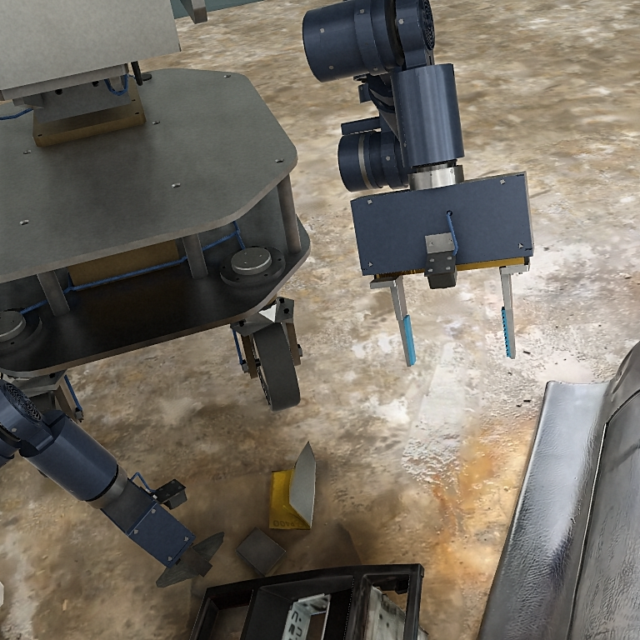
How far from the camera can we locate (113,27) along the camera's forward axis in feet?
2.828

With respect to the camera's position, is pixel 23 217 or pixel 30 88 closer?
pixel 30 88

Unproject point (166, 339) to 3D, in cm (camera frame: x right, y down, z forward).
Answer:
(-19.8, 2.5, 95.6)

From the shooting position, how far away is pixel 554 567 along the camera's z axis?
0.894 m

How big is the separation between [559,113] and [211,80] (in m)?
1.068

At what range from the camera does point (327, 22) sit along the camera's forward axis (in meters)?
0.662

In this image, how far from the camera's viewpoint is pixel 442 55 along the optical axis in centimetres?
238.7

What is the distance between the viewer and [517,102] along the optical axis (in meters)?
2.033

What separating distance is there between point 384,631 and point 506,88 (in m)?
1.700

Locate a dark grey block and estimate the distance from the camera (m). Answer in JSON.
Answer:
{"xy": [263, 553], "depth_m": 0.975}

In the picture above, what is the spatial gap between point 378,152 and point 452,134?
26.4 centimetres

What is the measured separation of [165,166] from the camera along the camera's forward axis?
3.332 feet

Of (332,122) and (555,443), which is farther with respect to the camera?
(332,122)

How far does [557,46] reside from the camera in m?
2.328

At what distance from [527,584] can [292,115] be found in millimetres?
1584

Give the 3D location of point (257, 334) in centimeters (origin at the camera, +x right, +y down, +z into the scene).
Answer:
(-9.0, 2.1, 108.1)

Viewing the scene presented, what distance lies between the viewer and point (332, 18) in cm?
66.1

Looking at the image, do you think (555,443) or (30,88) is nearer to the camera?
(30,88)
